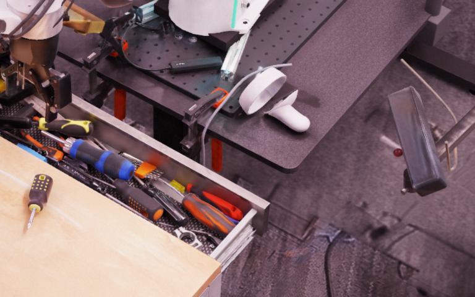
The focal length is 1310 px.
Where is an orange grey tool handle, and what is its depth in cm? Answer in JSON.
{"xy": [201, 210], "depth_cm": 213.6}
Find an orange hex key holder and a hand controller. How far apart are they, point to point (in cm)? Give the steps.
Orange hex key holder: at (147, 168), depth ≈ 221.1 cm
Hand controller: at (257, 94), depth ≈ 225.7 cm
Gap across the image ≈ 22.6 cm
Depth gap = 225.7 - 221.1 = 4.6 cm
Distance = √(gap across the image² + depth gap²) = √(22.6² + 4.6²) = 23.1 cm
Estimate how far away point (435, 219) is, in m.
3.168
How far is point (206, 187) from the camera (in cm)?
216.7
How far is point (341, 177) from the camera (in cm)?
324.8
